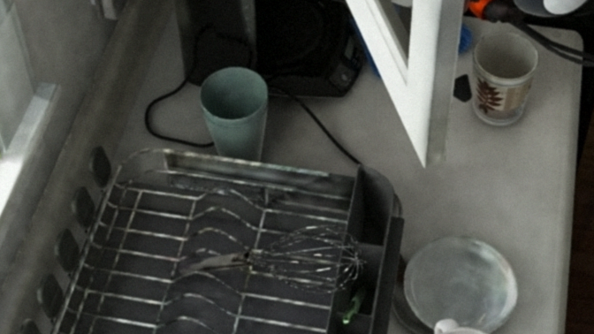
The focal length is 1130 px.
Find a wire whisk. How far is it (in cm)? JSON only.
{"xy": [238, 257], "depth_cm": 132.8}
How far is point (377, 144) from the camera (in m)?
1.576
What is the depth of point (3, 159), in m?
1.231
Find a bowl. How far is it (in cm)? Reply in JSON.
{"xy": [488, 291], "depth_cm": 140.5}
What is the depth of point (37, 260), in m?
1.377
